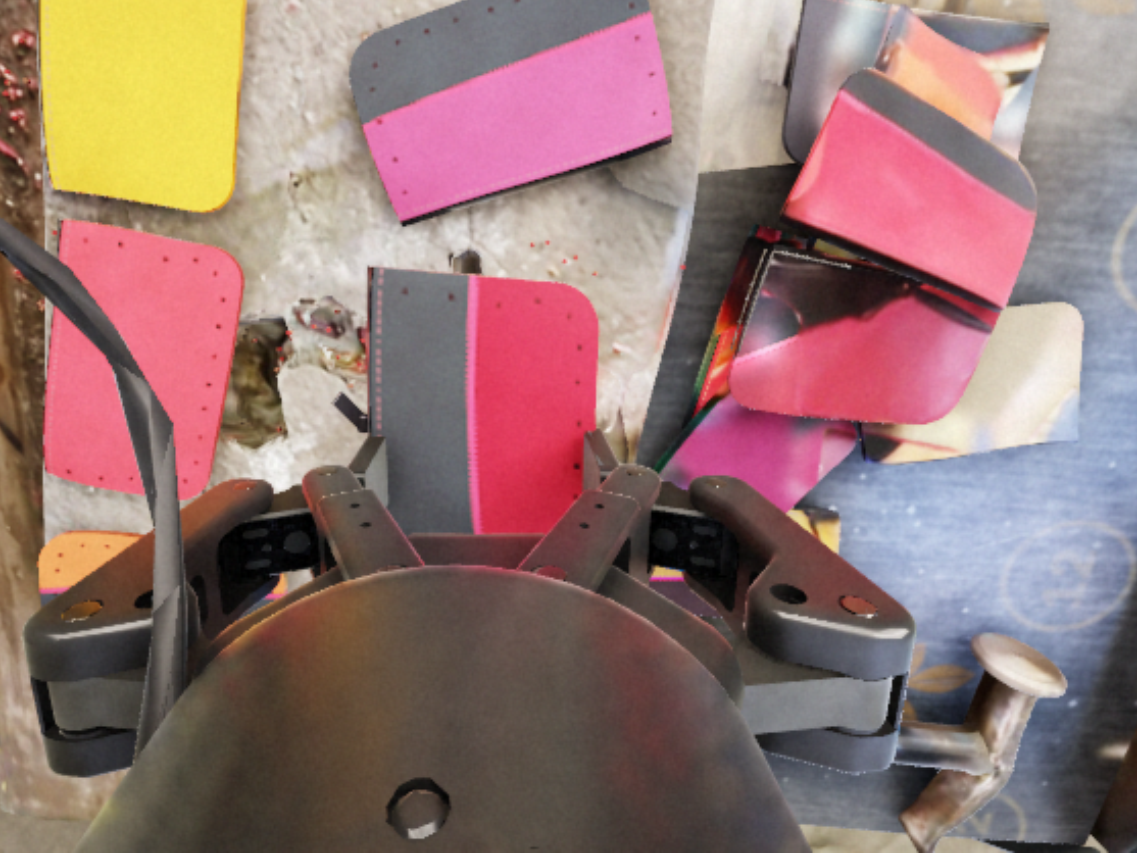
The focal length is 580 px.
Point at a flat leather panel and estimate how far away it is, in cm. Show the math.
Location: (817, 307)
Edge pixels: (840, 420), (886, 269)
Size in the image = √((886 - 840)² + (420 - 269)²) = 158 px
Real size ≈ 7.2 cm
Distance = focal length · real size / size in the image = 580 · 7.2 / 158 = 26.4 cm
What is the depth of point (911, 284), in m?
0.24
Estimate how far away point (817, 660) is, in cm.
9.1
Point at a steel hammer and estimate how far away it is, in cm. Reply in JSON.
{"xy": [966, 766], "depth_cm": 32.3}
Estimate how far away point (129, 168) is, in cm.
22.4
